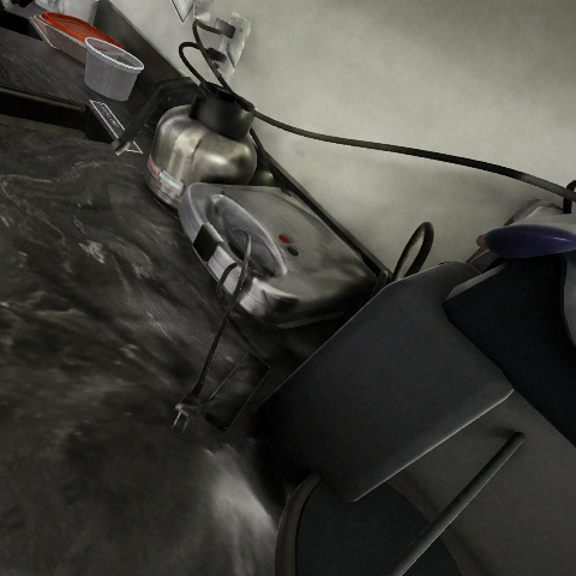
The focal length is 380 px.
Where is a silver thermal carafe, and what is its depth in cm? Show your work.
Position in the image: (222, 143)
Edge pixels: (151, 193), (226, 103)
Span in pixels = √((226 − 151)² + (193 − 103)²) = 117 px
Real span ≈ 16.9 cm
Distance from the camera = focal length × real span / span in pixels = 380 × 16.9 / 117 = 54.9 cm
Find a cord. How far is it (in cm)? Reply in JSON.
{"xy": [209, 29], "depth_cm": 66.1}
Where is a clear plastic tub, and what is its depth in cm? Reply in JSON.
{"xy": [118, 73], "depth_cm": 75.3}
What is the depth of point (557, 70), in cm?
39.5
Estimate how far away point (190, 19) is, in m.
0.81
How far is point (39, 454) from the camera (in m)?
0.26
